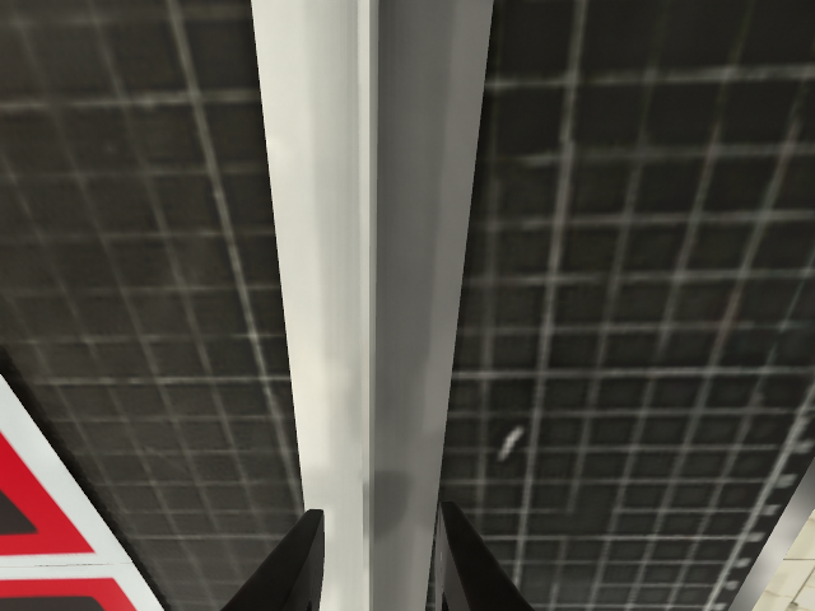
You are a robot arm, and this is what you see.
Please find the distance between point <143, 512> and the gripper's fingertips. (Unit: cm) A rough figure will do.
approx. 6 cm
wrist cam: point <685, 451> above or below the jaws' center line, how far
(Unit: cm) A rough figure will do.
up 1 cm
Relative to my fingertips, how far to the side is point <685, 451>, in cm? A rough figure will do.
right 6 cm
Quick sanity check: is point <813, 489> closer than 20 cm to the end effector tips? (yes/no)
yes
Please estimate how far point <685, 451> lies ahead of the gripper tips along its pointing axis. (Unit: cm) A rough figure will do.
approx. 1 cm
